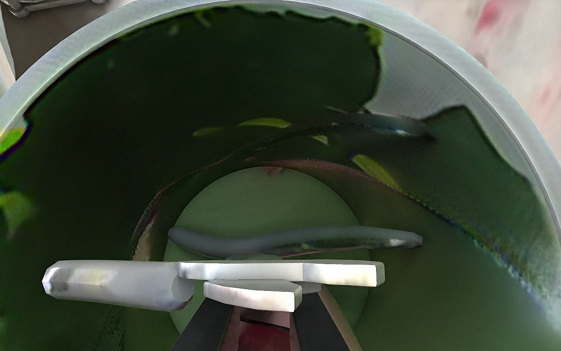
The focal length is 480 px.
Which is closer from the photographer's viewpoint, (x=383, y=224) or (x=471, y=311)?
(x=471, y=311)

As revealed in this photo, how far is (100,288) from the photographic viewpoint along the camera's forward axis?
0.389 ft

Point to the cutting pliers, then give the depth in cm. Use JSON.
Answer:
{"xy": [233, 277], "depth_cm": 9.0}

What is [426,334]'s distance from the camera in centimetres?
18.0

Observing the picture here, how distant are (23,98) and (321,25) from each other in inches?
3.27

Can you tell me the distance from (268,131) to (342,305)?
0.100 metres

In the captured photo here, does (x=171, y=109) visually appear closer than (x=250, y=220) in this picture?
Yes

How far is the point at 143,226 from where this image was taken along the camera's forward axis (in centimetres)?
21.5

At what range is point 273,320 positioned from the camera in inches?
5.84

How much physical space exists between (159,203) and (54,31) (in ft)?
0.418

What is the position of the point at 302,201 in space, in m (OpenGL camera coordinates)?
(0.012, -0.014, -0.252)

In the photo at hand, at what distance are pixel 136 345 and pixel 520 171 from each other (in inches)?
6.35

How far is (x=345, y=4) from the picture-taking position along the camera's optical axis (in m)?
0.128

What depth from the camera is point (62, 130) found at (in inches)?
5.54

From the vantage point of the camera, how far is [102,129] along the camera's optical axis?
0.155 metres

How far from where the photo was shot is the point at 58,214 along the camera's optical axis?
6.14 inches

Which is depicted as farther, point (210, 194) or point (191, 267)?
point (210, 194)

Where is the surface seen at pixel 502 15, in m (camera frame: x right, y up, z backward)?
(0.128, 0.092, -0.272)
